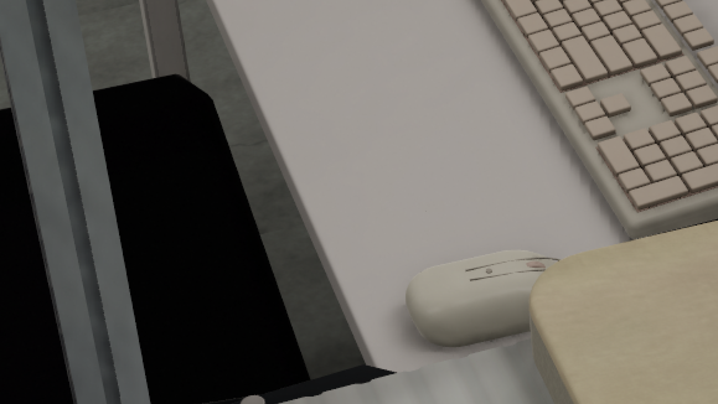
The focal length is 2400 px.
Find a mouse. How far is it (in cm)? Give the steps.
Location: (471, 286)
Opposite edges: (477, 256), (495, 339)
Apparent size = √((495 - 477)² + (339 - 256)²) = 85 px
Real size ≈ 5.8 cm
Depth = focal length · real size / apparent size = 2400 · 5.8 / 85 = 163.8 cm
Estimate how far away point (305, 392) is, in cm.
141.9
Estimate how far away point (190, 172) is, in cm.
225.0
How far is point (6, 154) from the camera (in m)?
2.303
